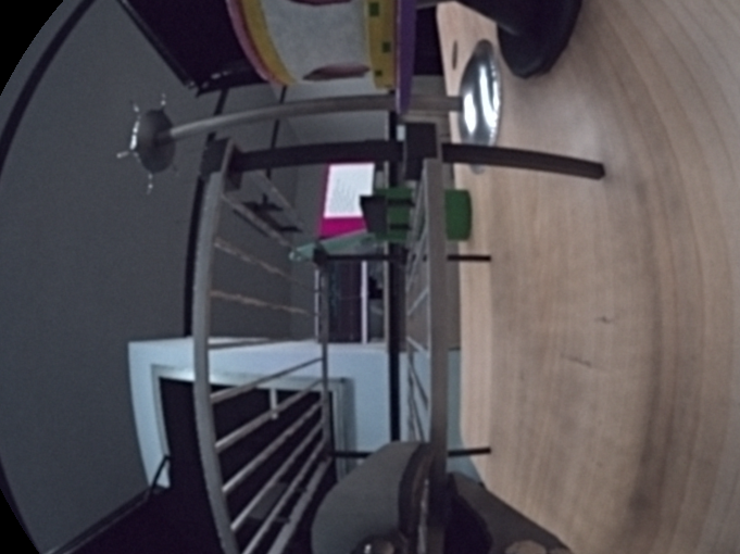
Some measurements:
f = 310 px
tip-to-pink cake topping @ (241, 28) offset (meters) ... left 0.080; up 0.179; forward 0.011
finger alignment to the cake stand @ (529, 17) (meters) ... right 0.060; up 0.214
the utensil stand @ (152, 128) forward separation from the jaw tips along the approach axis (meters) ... 0.186
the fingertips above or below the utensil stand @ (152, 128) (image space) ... below
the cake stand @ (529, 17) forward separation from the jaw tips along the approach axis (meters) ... 0.042
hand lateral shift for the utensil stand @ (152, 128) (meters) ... left 0.317
